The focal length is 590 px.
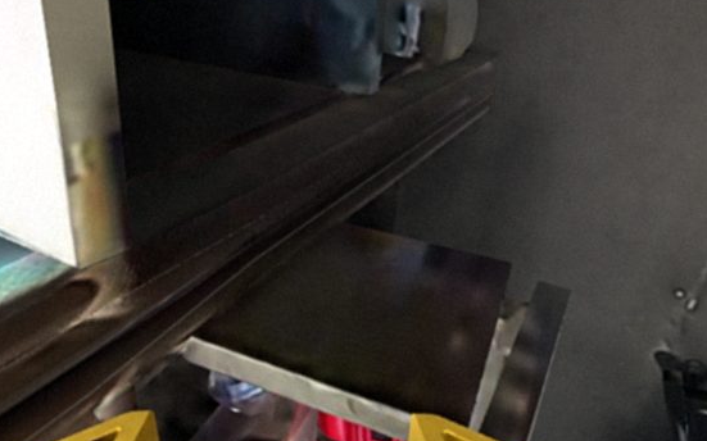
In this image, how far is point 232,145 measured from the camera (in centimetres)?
36.4

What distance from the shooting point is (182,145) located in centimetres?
34.2

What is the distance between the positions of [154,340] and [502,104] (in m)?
0.57

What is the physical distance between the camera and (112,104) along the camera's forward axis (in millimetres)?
198

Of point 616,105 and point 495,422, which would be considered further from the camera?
point 616,105

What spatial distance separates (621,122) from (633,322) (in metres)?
0.25

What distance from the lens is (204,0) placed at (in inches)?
20.21

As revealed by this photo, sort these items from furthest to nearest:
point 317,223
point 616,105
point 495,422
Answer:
point 616,105 → point 317,223 → point 495,422

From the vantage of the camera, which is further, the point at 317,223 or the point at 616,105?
the point at 616,105

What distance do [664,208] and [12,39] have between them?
68.1cm

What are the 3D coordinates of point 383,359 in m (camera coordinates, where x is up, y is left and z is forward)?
(-0.067, -0.013, 0.289)

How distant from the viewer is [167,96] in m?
0.43

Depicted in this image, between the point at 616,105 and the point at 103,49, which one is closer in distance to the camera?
the point at 103,49

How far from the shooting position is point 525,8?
67.1 centimetres

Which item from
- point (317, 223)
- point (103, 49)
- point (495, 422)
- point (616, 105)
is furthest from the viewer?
point (616, 105)

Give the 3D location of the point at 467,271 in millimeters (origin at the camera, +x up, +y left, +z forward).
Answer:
(-30, -68, 366)

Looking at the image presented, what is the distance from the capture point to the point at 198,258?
10.85 inches

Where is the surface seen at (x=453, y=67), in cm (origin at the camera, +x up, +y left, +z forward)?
(16.3, -10.3, 63.1)

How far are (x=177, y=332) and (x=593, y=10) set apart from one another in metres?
0.57

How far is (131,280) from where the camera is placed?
0.23 m

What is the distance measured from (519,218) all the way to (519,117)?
130mm

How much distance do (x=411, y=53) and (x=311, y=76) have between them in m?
0.17

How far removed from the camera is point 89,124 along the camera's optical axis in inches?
7.56
